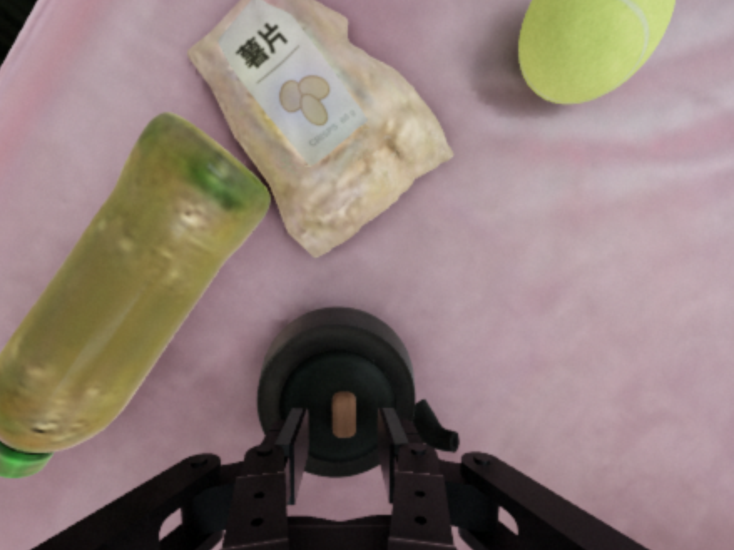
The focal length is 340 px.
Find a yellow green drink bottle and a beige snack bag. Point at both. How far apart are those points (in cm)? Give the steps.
Yellow green drink bottle: at (131, 296), depth ≈ 16.3 cm
Beige snack bag: at (300, 112), depth ≈ 18.6 cm
Gap across the image ≈ 12.7 cm
Depth gap = 18.6 - 16.3 = 2.3 cm
Total distance = √(gap across the image² + depth gap²) = √(12.7² + 2.3²) = 12.9 cm
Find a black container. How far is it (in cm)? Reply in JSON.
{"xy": [308, 331], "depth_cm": 17.7}
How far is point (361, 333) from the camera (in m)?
0.177
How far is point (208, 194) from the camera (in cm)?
15.7
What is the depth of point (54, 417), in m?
0.170
